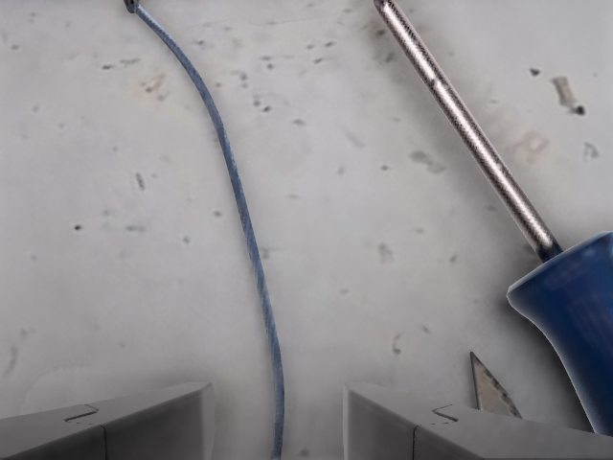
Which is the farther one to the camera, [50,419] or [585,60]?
[585,60]

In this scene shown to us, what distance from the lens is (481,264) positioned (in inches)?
5.92

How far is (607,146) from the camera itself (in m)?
0.158

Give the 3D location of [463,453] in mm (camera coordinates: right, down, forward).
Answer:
(14, 19, 61)

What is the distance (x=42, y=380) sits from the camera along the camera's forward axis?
0.472ft

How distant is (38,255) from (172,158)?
35 millimetres

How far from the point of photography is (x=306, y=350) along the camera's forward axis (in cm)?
14.5

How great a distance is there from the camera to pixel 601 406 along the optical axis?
0.127 meters

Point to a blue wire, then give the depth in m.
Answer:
[242,209], 0.151 m

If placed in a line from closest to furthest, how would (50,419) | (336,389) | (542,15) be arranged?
1. (50,419)
2. (336,389)
3. (542,15)

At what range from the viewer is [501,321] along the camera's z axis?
147mm

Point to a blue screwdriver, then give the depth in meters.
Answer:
(580, 276), 0.127 meters

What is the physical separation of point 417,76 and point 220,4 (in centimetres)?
4.9

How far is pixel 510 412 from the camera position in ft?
0.457

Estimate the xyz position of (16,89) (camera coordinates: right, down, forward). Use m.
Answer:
(-0.066, -0.032, 0.161)

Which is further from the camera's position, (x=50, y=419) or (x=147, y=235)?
(x=147, y=235)

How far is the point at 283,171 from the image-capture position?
0.156 m

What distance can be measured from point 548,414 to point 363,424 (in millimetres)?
58

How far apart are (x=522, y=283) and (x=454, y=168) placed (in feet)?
0.113
